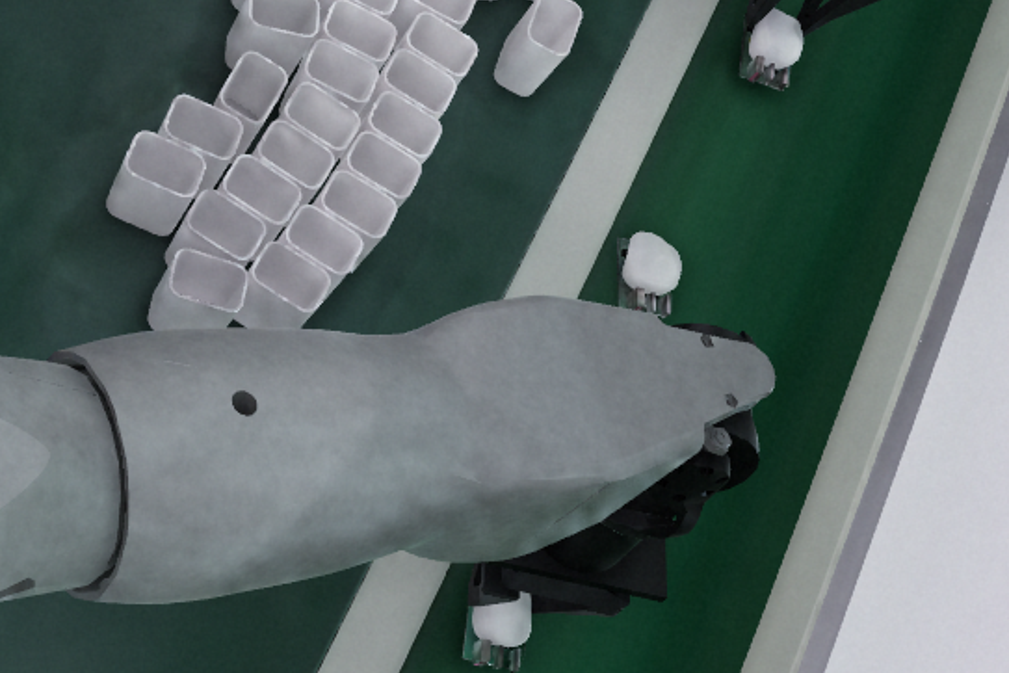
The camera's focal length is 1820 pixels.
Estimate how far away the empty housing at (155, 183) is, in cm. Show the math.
Real size ≈ 4.2 cm
Edge pixels: (120, 168), (191, 200)
Apparent size = sqrt((191 - 120)^2 + (200 - 168)^2) = 78 px
Distance = focal length * real size / apparent size = 1820 * 4.2 / 78 = 98.0 cm
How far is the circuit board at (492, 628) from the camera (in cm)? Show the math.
Real size ≈ 3.6 cm
Edge pixels: (466, 626), (529, 633)
Apparent size = sqrt((529 - 466)^2 + (633 - 626)^2) = 63 px
Distance = focal length * real size / apparent size = 1820 * 3.6 / 63 = 104.0 cm
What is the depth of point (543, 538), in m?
0.81
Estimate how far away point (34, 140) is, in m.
1.04
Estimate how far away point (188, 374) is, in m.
0.67
